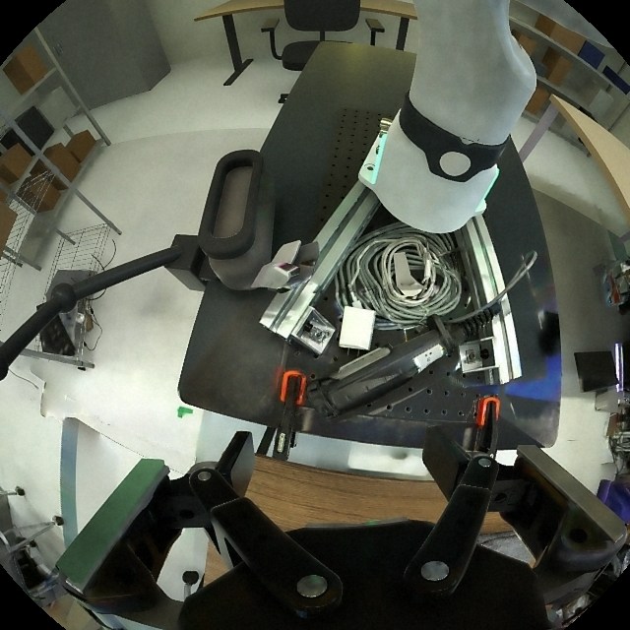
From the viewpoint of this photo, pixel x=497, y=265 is 0.328 meters away.
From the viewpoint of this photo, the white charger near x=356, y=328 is 0.320 meters away.
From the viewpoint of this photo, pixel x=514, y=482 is 0.068 meters away.
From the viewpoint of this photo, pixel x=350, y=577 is 0.042 meters away.
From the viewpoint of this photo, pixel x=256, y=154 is 0.318 meters away.
